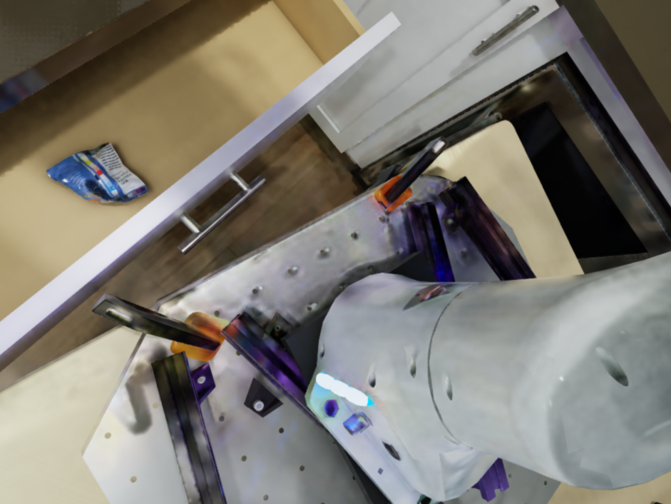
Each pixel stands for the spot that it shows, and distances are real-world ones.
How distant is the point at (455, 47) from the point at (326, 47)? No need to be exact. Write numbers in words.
thirty-six centimetres
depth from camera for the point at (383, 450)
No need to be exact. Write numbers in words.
forty centimetres
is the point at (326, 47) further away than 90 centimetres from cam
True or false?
false
